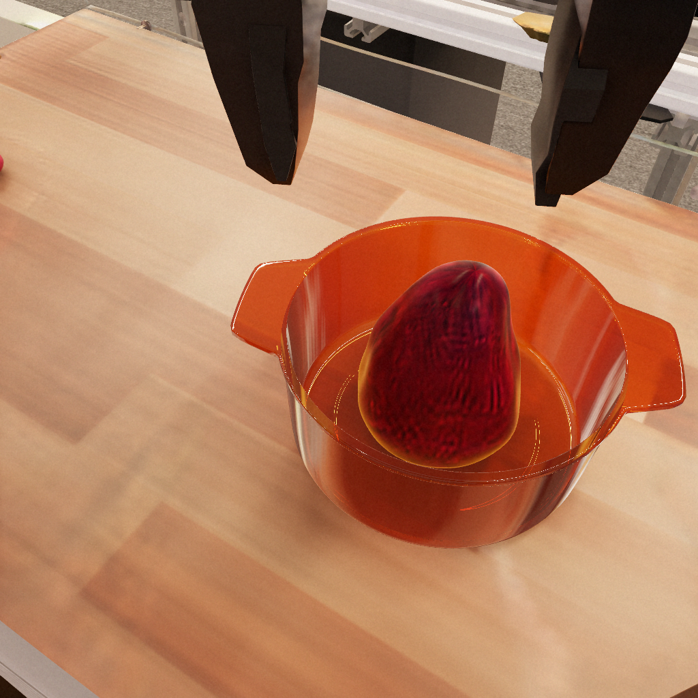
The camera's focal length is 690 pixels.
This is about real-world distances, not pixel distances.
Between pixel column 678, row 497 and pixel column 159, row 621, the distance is 13 cm.
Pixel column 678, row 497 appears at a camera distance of 18 cm.
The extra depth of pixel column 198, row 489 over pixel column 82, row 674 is 3 cm.
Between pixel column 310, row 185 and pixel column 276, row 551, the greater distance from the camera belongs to pixel column 310, row 185.
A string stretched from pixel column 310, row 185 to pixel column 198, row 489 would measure 13 cm.
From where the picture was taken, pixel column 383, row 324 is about 17 cm away.
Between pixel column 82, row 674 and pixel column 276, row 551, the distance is 5 cm.
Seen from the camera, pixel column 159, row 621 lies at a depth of 15 cm.
